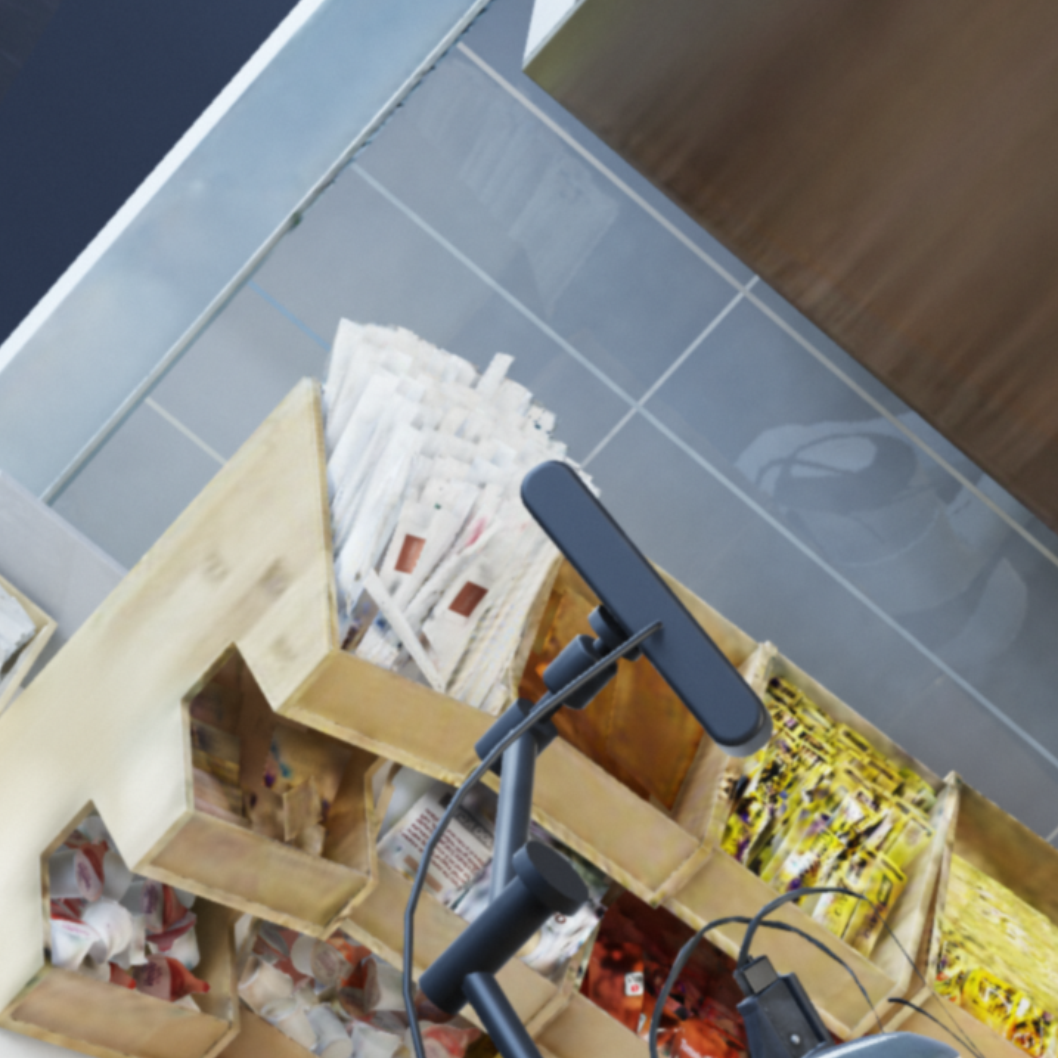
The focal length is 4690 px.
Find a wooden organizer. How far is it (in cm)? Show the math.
Pixel: (90, 831)
Edge pixels: (76, 633), (369, 894)
Size in pixels = √((369 − 76)² + (894 − 633)²) = 392 px
Actual size ≈ 22.9 cm
Depth = focal length × actual size / size in pixels = 4690 × 22.9 / 392 = 274.0 cm
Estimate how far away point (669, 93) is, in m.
2.580
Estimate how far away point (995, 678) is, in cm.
308.0
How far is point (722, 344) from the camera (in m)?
2.988
